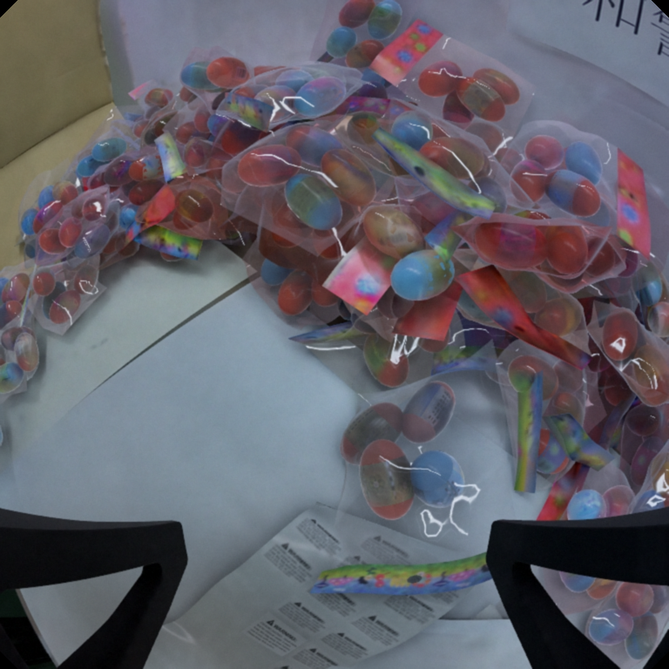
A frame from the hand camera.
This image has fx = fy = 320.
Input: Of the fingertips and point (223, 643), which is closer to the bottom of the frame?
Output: point (223, 643)
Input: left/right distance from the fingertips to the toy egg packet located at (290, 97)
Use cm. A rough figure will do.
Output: left by 3
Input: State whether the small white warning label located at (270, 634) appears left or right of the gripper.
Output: left
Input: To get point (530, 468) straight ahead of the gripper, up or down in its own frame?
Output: down
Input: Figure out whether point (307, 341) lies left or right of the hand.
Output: left
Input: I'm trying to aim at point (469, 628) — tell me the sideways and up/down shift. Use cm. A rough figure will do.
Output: right by 8 and down by 11
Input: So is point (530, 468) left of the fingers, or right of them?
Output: right
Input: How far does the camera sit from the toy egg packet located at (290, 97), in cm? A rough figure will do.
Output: 17
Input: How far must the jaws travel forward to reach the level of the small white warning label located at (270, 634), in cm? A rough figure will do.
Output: 6
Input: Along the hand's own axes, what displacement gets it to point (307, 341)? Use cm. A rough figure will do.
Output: left by 2, up by 7 and forward by 16
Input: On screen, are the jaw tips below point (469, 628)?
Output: no
